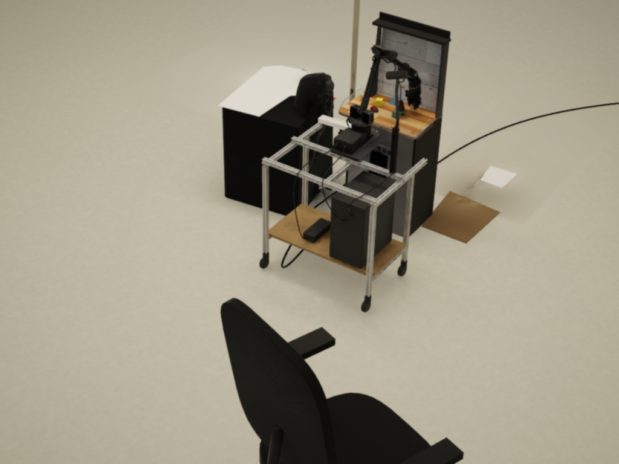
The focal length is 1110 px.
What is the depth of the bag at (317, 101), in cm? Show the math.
Physical size ≈ 18.7 cm
Edge pixels: (294, 101), (333, 102)
Size in the image = √((333 − 294)² + (102 − 101)²) = 39 px
Distance from the camera = focal length × physical size ÷ size in the image = 1110 × 18.7 ÷ 39 = 532.2 cm
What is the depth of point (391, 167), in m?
4.471
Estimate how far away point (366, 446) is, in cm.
334.6
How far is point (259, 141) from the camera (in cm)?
504.1
